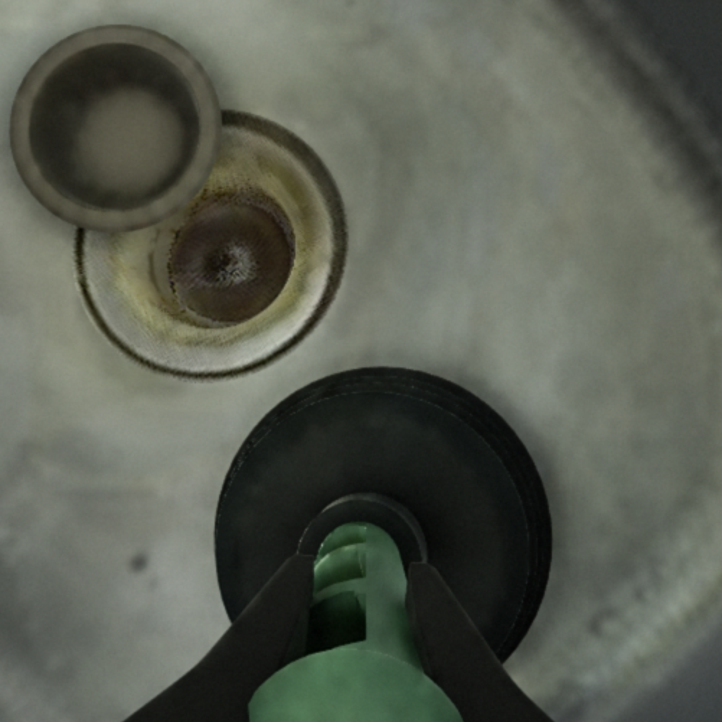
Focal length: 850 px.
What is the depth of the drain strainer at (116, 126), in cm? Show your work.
True size ≈ 6.9 cm
Opposite edges: (40, 203), (190, 53)
Size in the image = √((190 − 40)² + (203 − 53)²) = 212 px
Distance = focal length × true size / size in the image = 850 × 6.9 / 212 = 27.7 cm
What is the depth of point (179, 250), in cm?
31.9
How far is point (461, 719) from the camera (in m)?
0.07
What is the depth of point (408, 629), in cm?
9.7
